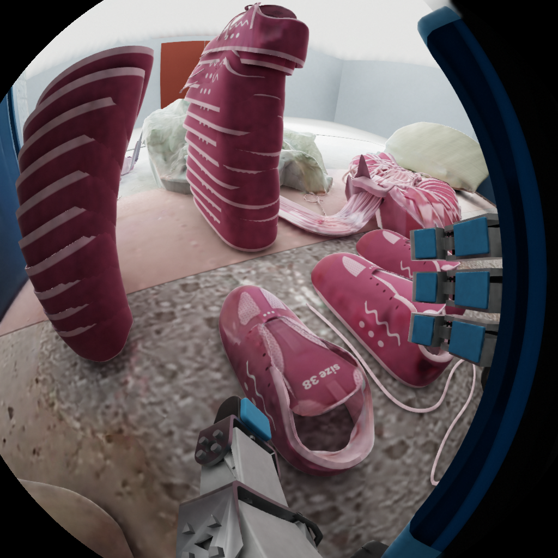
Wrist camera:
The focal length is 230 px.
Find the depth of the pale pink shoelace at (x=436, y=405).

0.238 m

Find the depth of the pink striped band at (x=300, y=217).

0.526 m

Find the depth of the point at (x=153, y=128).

0.573 m

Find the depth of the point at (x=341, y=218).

0.538 m

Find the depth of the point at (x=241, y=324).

0.249 m

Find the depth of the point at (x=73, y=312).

0.151 m

